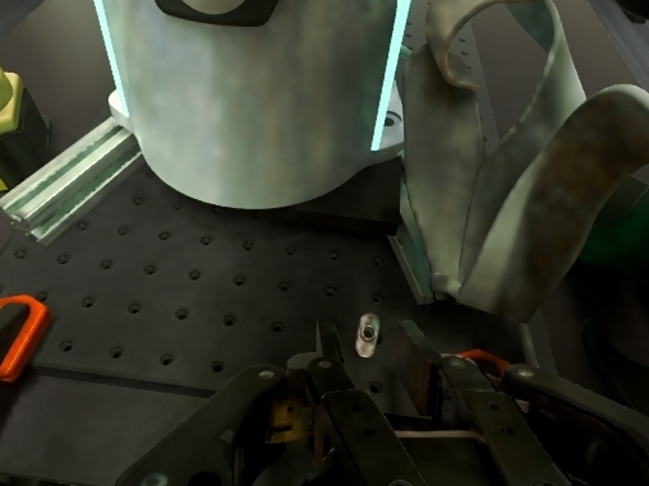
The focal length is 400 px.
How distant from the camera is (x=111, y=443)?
6.61 inches

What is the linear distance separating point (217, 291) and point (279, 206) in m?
0.057

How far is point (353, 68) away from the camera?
0.627 ft

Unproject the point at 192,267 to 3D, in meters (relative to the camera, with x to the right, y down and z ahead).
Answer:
(-0.075, 0.015, 0.221)

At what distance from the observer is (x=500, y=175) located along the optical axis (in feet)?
0.564

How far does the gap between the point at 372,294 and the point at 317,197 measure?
6.1cm

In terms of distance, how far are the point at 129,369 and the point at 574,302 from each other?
24.8 centimetres

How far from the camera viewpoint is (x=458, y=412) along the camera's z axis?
0.337ft

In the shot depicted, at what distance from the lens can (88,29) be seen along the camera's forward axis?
1.349ft

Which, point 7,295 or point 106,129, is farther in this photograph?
point 106,129

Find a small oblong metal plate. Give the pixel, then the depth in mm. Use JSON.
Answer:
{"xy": [362, 342], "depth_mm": 196}

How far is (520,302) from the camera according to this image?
0.578ft

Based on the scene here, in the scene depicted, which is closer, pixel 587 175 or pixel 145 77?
pixel 587 175

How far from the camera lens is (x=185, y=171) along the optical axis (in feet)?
0.681

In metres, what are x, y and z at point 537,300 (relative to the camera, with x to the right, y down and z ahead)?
(0.090, 0.026, 0.175)

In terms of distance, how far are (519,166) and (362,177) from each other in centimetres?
8.7

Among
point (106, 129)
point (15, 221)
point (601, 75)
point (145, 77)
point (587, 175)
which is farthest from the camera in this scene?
point (601, 75)

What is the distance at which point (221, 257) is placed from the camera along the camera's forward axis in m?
0.227
